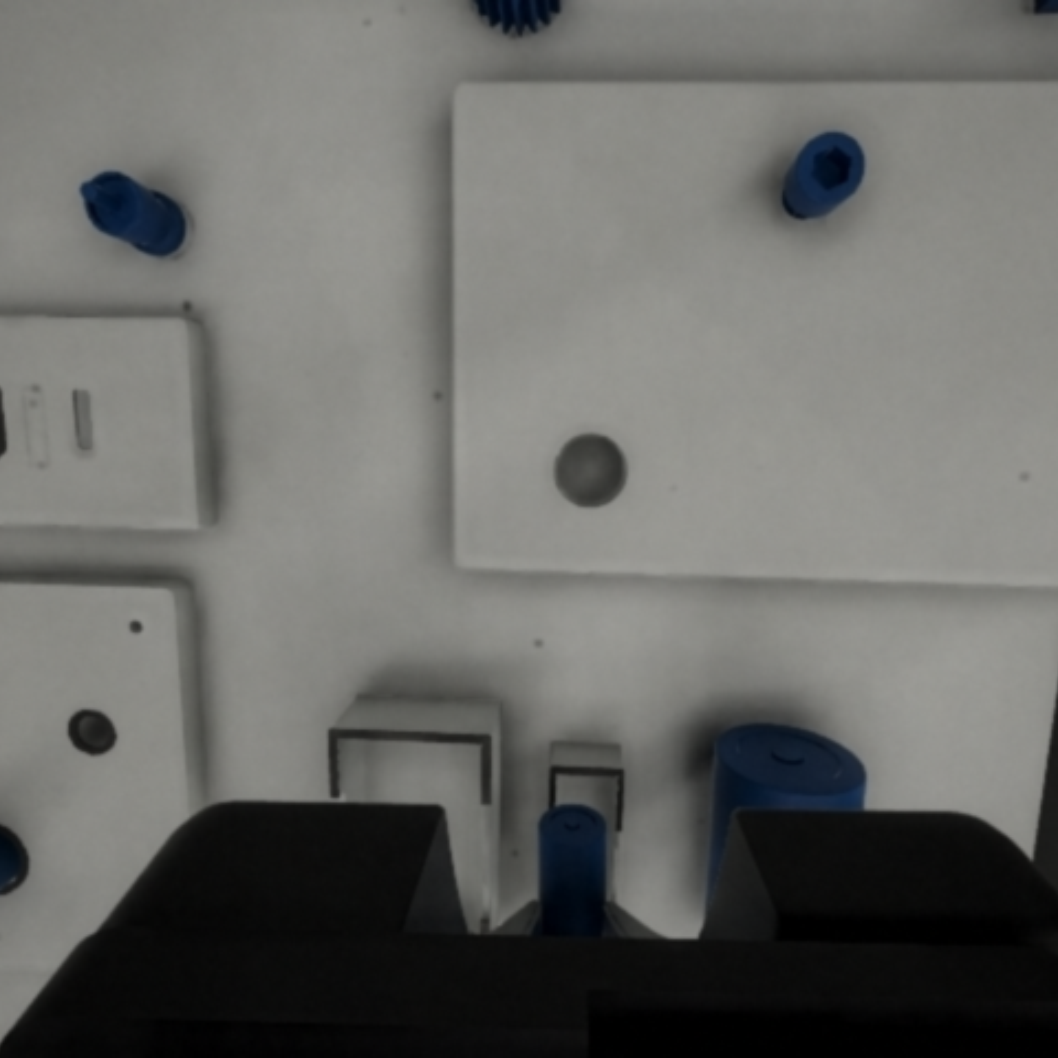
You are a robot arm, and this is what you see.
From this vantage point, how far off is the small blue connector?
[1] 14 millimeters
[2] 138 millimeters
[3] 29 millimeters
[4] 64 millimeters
[2]

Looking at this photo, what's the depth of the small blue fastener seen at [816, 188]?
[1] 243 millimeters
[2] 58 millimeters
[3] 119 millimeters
[3]

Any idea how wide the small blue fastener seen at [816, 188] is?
13 millimeters.

